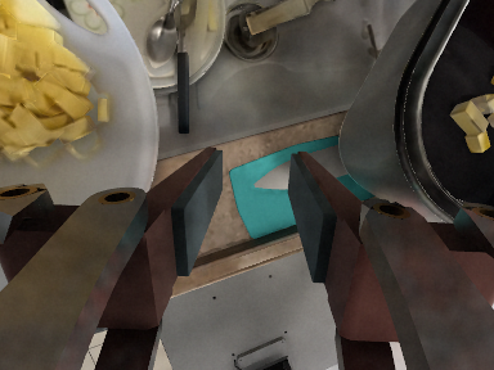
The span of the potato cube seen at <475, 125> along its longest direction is 4 centimeters.
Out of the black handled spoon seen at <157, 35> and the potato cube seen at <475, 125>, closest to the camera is the potato cube.
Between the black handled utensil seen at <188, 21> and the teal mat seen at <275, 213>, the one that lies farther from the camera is the black handled utensil.
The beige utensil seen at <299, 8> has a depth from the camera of 37 centimeters.
